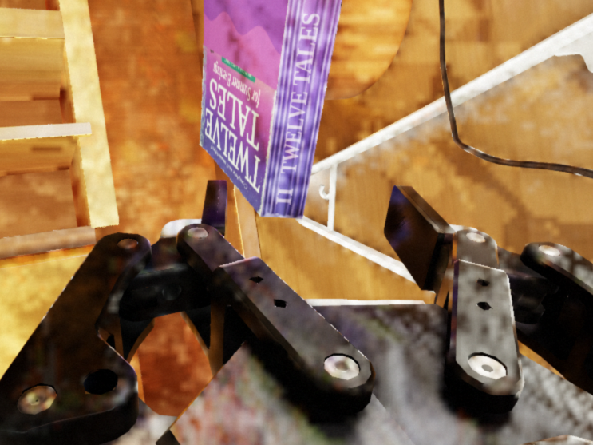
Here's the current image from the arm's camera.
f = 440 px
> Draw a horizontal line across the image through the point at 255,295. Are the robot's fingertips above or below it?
In the image, the robot's fingertips are above the point at 255,295.
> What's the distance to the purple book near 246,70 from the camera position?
It's 24.2 cm away.
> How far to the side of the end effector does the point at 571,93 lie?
Just about 10.1 cm to the right.
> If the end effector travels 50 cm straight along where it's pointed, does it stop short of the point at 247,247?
No.
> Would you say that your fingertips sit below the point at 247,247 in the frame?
No.
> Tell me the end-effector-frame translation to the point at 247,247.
Using the gripper's own axes, the move from the fingertips to the point at 247,247 is 0.9 cm to the left, 15.3 cm down and 21.0 cm forward.
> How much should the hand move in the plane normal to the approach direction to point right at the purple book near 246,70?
1.7 cm to the left and 3.4 cm up, roughly.
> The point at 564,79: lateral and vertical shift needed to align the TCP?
It needs 10.0 cm to the right and 4.3 cm up.
